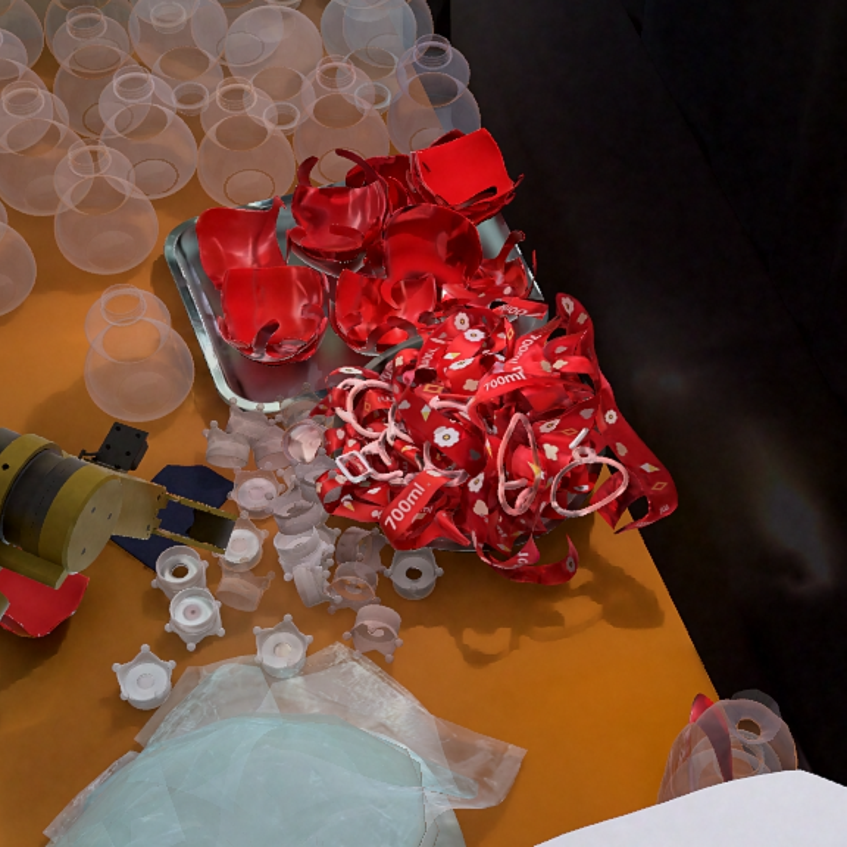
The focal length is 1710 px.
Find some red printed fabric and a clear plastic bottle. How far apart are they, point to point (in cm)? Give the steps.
Red printed fabric: at (393, 521), depth ≈ 147.4 cm
Clear plastic bottle: at (136, 331), depth ≈ 153.6 cm
Difference in the image plane ≈ 29.1 cm
Depth difference = 153.6 - 147.4 = 6.2 cm
Straight-line distance = √(difference in the image plane² + depth difference²) = √(29.1² + 6.2²) = 29.8 cm
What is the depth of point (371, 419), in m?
1.580
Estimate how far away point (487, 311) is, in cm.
160.0
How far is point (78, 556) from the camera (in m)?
0.992
